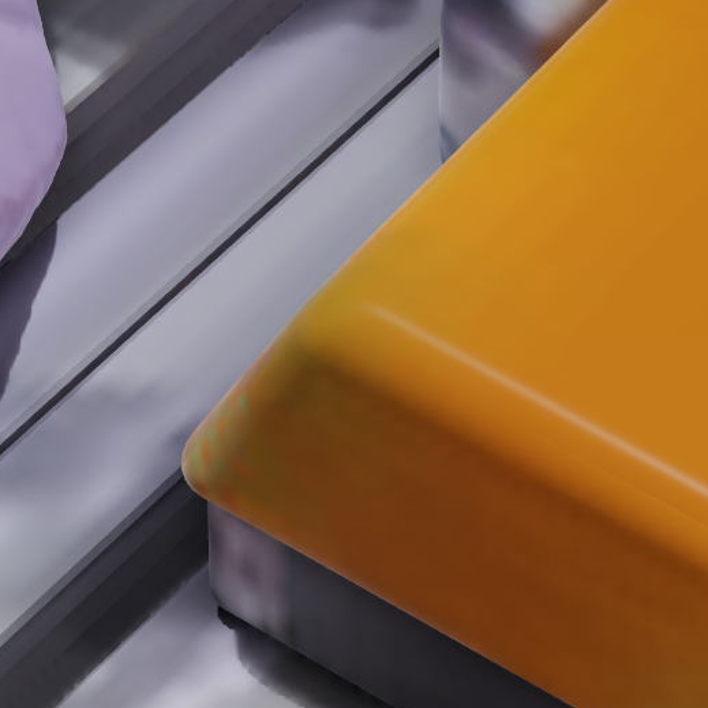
Measured in 3D, the distance from point column 118, row 329 to point column 438, row 259 is 0.084m.
The estimated distance from point column 441, row 322 to point column 585, row 33 is 0.044m.
Point column 438, row 259 sits 0.507m from the camera.
